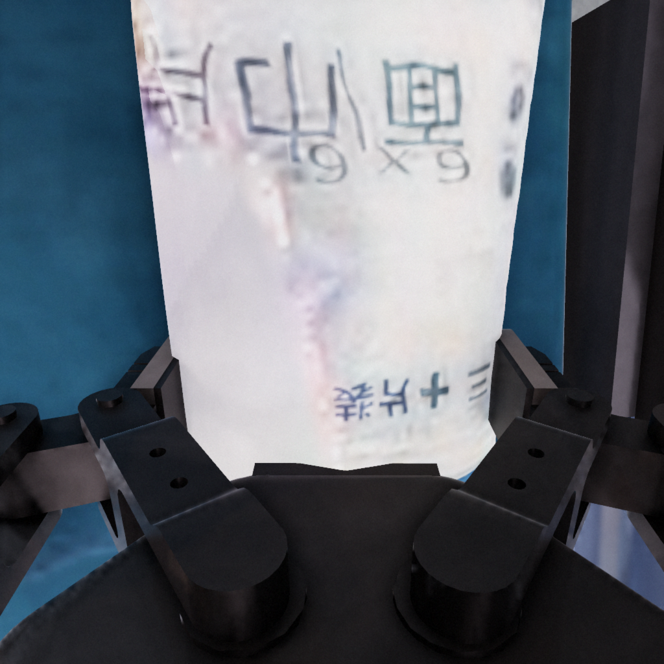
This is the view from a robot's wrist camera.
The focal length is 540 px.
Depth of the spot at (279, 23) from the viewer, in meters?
0.104m

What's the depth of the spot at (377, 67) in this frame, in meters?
0.109m

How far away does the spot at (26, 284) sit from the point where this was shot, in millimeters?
147mm

